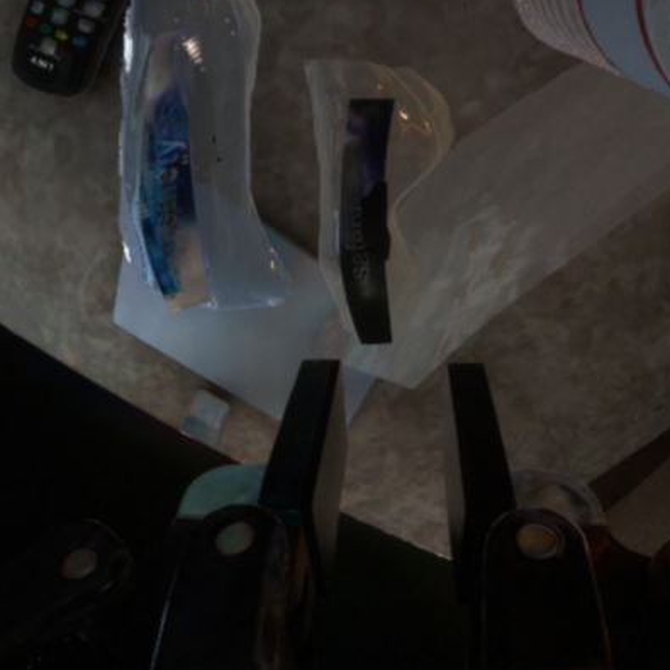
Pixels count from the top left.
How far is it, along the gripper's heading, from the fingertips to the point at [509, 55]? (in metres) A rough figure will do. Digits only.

0.18

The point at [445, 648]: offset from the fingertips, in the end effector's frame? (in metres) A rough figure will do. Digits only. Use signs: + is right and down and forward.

(0.02, 0.18, 0.05)

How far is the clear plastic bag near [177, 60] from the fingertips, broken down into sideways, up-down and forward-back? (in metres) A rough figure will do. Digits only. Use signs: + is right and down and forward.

(-0.08, -0.07, 0.11)

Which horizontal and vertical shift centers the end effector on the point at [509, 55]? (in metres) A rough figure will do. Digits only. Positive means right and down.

(0.05, -0.07)

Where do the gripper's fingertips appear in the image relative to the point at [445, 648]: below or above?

Above

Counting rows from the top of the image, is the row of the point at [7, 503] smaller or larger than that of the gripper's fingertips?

Larger

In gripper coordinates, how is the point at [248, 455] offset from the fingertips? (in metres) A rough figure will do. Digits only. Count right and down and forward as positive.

(-0.11, 0.19, 0.21)

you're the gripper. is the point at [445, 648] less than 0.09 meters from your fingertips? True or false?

False

